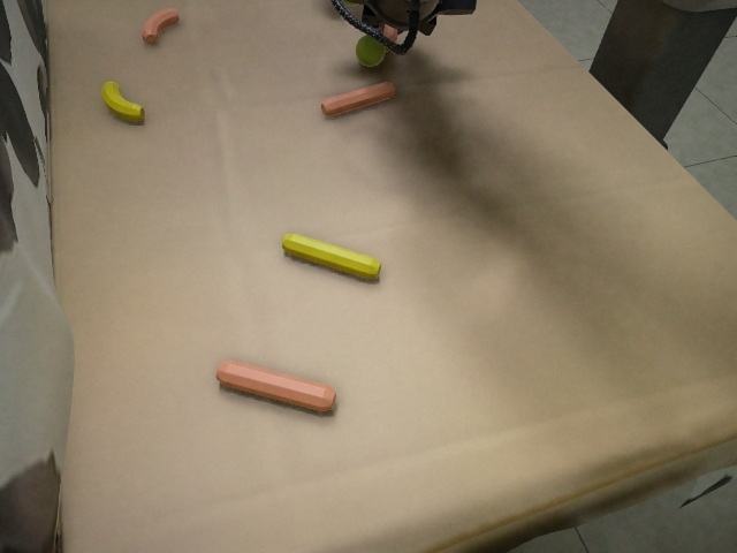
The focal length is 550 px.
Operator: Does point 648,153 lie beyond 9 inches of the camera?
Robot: Yes.
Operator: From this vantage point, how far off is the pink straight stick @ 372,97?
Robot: 23.3 inches.
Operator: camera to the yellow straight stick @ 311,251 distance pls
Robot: 17.9 inches.
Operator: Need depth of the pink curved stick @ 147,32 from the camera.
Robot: 25.1 inches.
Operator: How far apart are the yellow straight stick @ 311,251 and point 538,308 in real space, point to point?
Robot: 7.5 inches.
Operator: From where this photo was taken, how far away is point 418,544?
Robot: 13.4 inches.
